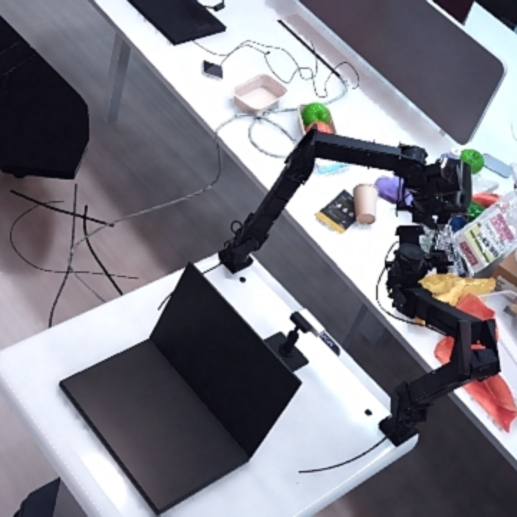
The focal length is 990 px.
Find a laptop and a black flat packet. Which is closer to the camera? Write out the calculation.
Laptop: pixel (170, 394), depth ~ 224.2 cm
Black flat packet: pixel (343, 204), depth ~ 279.1 cm
Comparison: 224.2 < 279.1
Answer: laptop
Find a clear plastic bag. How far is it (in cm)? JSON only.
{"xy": [496, 229], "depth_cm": 262.6}
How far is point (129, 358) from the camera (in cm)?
229.2
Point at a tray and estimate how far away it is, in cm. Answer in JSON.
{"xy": [256, 98], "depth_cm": 306.9}
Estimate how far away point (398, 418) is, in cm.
221.3
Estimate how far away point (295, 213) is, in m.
2.74
